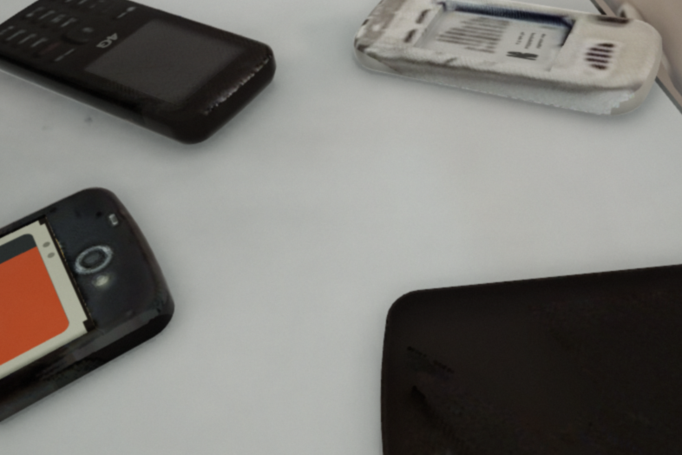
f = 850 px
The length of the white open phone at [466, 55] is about 12 centimetres.
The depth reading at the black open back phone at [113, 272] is 26 centimetres.
